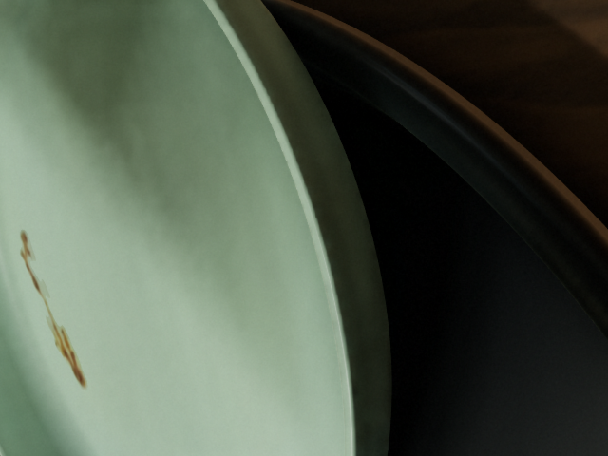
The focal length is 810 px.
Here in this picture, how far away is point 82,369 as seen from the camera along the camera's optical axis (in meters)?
0.237

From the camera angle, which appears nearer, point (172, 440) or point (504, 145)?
point (504, 145)

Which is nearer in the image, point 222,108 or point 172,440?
point 222,108

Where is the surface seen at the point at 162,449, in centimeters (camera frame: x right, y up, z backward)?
(-3.7, -5.8, -21.2)

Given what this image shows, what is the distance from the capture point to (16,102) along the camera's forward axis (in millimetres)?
226

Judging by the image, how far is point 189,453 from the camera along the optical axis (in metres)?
0.202

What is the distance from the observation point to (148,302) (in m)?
0.199

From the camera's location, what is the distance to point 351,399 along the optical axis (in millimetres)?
123

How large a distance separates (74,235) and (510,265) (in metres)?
0.127

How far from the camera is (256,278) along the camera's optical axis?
164 millimetres

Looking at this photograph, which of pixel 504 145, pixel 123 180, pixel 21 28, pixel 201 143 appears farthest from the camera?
pixel 21 28

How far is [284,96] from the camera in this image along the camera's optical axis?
12.3cm

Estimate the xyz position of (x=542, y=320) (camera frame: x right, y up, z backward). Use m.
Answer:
(0.040, -0.015, -0.135)

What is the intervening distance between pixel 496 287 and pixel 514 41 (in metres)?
0.042

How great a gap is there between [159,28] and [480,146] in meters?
0.082

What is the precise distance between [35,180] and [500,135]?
5.99 inches

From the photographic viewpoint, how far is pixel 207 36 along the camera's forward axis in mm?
157

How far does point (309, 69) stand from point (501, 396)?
7.1 cm

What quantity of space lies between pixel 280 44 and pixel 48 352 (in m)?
0.158

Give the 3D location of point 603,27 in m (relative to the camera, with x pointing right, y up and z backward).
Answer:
(0.047, 0.031, -0.126)

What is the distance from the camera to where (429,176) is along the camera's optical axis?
15.0 cm

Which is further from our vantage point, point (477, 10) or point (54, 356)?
point (54, 356)

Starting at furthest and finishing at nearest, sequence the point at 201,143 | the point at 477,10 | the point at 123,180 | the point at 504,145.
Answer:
the point at 123,180 > the point at 201,143 > the point at 477,10 > the point at 504,145
